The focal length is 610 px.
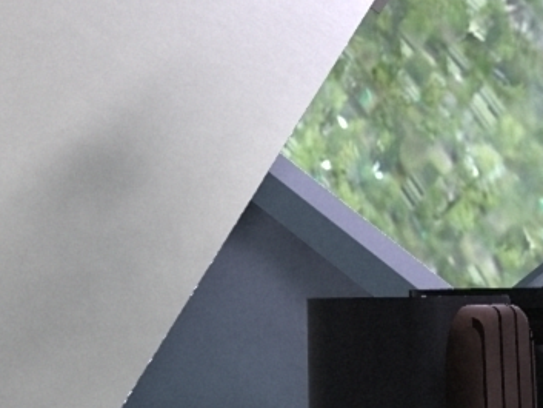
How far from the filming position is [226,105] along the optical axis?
0.230m

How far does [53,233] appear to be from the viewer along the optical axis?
162mm

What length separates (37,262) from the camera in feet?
0.506

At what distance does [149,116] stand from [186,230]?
4.8 centimetres

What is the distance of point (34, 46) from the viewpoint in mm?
206

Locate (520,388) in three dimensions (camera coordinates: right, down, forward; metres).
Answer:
(0.022, 0.016, 0.052)

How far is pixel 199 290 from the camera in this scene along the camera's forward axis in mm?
1181

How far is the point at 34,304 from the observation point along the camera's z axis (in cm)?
14.7

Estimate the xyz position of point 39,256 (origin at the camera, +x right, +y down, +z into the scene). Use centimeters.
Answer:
(-5.9, 1.4, 15.6)

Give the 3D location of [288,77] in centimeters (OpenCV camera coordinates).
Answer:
(0.8, -5.3, 26.1)

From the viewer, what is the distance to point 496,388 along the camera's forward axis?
0.154 ft

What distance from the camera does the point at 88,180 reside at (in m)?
0.178

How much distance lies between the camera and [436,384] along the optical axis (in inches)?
1.74
